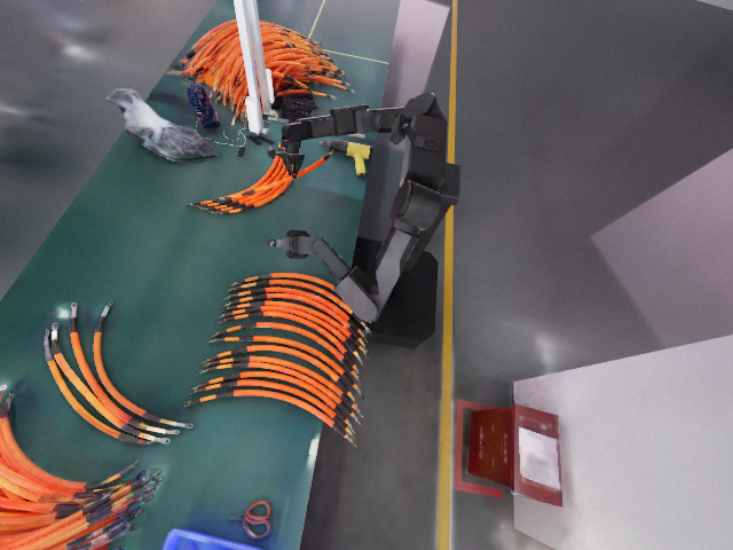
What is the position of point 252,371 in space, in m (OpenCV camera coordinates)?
(-0.407, 0.346, 1.120)

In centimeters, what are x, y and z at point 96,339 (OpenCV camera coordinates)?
(-93.4, 22.4, 108.6)

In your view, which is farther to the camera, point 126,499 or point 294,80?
point 294,80

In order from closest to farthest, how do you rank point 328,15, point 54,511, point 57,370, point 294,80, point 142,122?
1. point 54,511
2. point 57,370
3. point 142,122
4. point 294,80
5. point 328,15

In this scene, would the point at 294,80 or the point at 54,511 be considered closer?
the point at 54,511

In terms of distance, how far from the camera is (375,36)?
217.9 centimetres

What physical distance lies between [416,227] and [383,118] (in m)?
0.55

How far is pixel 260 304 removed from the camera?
1.23 m

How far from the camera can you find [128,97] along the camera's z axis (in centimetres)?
137.0

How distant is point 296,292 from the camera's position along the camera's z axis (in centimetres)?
127.2

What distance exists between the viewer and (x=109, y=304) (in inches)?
45.44

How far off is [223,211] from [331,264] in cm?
67.9

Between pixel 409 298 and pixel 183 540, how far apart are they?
4.652ft

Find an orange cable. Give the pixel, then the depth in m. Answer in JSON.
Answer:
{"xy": [312, 324], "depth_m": 1.223}

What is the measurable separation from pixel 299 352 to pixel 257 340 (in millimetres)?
164

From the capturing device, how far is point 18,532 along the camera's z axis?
0.81 meters

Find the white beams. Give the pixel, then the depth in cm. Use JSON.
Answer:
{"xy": [255, 115], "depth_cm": 150.1}

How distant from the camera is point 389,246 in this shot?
95.8 centimetres

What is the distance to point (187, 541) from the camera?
0.91 meters
